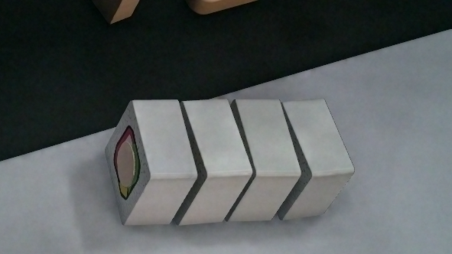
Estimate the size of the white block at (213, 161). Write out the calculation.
Actual size ≈ 10.0 cm
Edges: (107, 163), (350, 160)
Size in the image = √((350 - 107)² + (163 - 160)²) = 243 px
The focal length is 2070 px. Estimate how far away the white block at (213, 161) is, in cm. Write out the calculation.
Distance = focal length · actual size / size in the image = 2070 · 10.0 / 243 = 85.2 cm
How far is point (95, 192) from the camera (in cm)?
84.7
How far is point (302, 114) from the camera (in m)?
0.856
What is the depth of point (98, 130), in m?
0.874
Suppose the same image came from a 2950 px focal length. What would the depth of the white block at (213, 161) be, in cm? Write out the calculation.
Distance = focal length · actual size / size in the image = 2950 · 10.0 / 243 = 121.4 cm
